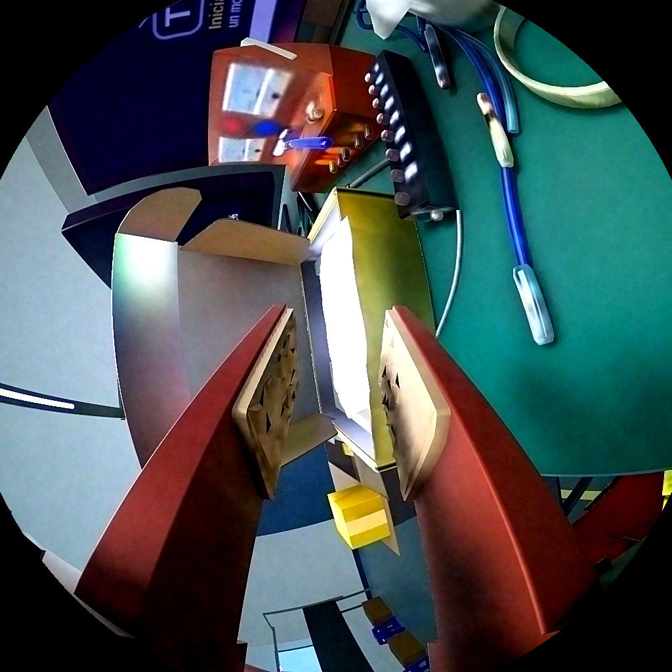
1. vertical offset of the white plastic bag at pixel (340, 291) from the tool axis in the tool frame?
down: 0.7 inches
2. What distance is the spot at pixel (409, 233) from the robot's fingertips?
6.0 inches
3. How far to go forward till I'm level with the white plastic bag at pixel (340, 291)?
4.8 inches
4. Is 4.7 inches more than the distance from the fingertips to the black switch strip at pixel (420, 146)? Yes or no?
no
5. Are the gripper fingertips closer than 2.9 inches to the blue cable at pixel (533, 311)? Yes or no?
no
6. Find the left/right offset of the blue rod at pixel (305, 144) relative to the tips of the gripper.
left: 1.3 inches
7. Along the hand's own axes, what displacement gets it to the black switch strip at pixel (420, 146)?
right: 2.1 inches, up: 3.5 inches, forward: 4.2 inches
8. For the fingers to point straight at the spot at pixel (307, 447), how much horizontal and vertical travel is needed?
left: 1.1 inches, down: 6.2 inches
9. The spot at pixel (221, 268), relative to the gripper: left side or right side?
left
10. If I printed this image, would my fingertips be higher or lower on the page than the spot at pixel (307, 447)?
higher
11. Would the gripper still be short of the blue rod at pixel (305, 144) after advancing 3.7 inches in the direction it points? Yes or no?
yes
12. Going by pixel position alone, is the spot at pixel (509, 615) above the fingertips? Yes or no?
no
